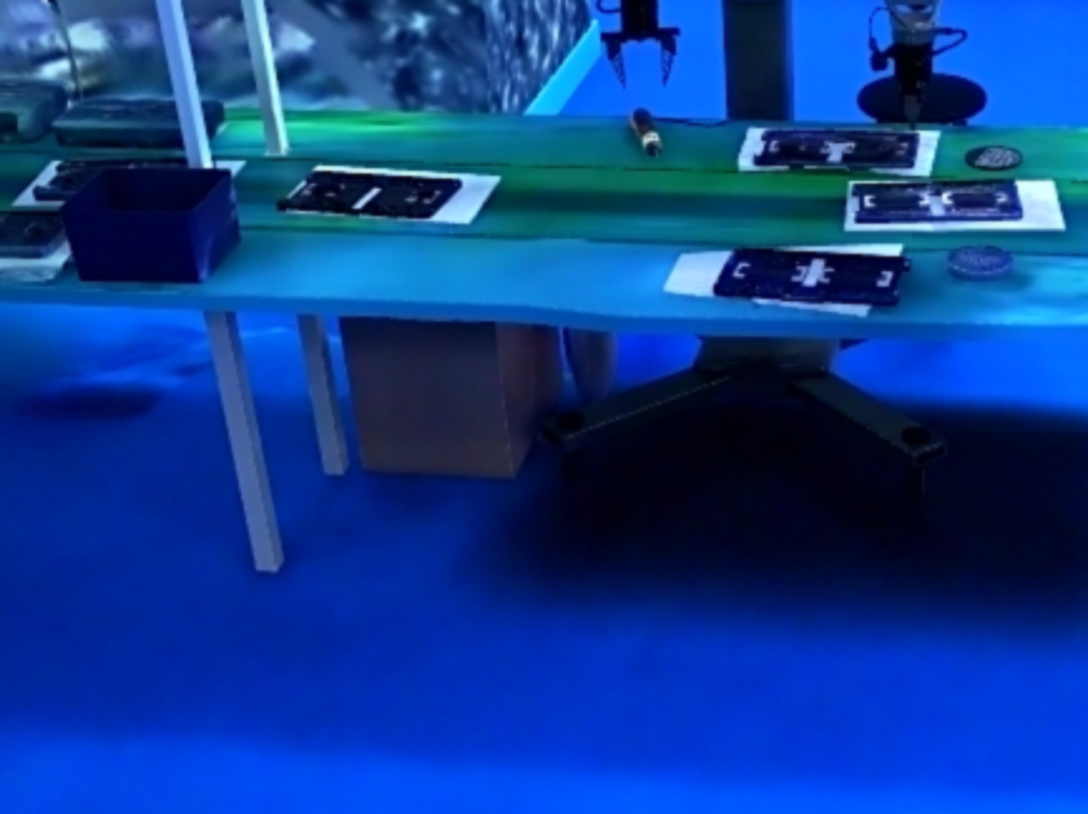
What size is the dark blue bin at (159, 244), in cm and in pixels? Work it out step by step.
True span ≈ 27.2 cm
Edges: (62, 226), (238, 226)
Span in the image = 238 − 62 = 176 px
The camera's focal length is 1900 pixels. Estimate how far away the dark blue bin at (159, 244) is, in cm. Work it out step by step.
Depth = focal length × true span / span in the image = 1900 × 27.2 / 176 = 293.6 cm
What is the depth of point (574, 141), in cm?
349.1
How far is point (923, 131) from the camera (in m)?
3.456
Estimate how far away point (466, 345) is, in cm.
364.1
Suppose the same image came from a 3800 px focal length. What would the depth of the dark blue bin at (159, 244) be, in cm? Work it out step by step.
Depth = focal length × true span / span in the image = 3800 × 27.2 / 176 = 587.3 cm
